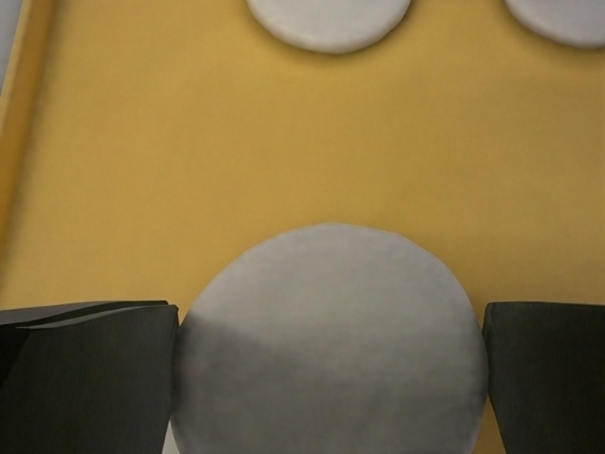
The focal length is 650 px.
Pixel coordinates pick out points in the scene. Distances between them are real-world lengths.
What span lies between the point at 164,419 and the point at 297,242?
0.122ft

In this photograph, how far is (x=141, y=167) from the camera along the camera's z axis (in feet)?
0.620

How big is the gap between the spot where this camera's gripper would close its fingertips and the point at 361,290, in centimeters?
0.7

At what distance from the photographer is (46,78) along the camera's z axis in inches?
7.69

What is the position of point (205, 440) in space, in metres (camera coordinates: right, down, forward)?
(-0.016, 0.036, 0.112)

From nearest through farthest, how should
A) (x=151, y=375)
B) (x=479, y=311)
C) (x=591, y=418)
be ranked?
(x=591, y=418)
(x=151, y=375)
(x=479, y=311)

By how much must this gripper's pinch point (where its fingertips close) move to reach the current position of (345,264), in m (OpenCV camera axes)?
(0.003, -0.006, 0.004)

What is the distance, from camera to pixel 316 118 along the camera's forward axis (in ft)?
0.632

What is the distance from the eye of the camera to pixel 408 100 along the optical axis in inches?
7.63

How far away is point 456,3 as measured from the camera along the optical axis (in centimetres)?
20.2

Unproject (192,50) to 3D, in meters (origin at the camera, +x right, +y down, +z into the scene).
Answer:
(-0.033, -0.053, 0.198)

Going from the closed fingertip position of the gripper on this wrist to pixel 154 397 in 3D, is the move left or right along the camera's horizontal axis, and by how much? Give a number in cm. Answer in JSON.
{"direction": "left", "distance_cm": 2.7}

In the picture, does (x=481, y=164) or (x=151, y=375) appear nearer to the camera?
(x=151, y=375)

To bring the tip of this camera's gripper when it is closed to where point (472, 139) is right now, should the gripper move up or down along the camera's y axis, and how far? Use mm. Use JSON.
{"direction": "up", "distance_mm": 38}

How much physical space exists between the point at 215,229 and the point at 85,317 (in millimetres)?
112

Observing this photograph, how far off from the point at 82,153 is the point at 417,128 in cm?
9.8

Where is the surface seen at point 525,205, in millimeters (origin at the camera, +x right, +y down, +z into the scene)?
(63, -6, 186)

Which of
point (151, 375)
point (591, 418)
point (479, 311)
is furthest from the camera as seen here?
point (479, 311)

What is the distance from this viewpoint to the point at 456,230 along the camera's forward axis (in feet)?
0.604

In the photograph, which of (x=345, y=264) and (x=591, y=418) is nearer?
(x=591, y=418)

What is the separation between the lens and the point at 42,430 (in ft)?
0.194

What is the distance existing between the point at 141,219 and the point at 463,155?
0.094m

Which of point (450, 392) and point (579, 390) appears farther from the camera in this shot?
point (450, 392)

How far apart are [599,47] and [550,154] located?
0.124 feet

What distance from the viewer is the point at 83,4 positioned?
0.202 meters

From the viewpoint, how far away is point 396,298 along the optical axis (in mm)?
115
